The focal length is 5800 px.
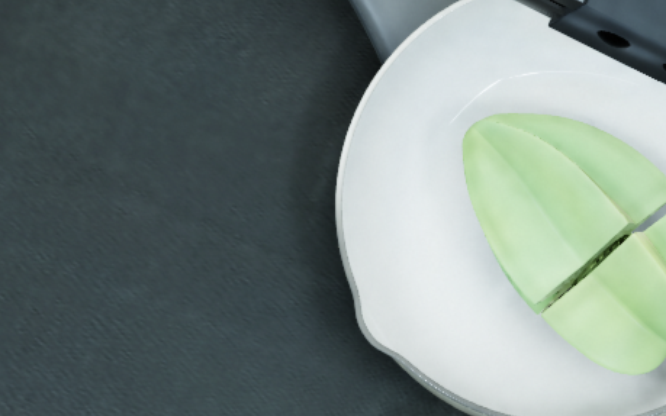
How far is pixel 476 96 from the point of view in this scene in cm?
148.8

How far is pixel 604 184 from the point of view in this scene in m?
1.448

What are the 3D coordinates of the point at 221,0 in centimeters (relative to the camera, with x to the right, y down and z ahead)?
(-2.9, -5.4, 150.9)

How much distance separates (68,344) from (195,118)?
2.68 inches

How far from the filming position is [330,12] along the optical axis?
150.4 cm

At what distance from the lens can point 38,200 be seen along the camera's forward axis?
1498mm

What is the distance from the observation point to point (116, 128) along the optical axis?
1.502 m

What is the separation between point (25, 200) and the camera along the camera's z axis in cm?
149.9

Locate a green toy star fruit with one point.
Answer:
[644, 283]

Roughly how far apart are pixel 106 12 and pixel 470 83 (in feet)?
0.326

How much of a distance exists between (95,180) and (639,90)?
0.467 feet

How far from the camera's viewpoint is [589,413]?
1457 millimetres

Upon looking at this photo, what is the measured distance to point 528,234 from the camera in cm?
144.1

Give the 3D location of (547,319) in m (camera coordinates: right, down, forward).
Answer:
(0.053, 0.028, 1.438)
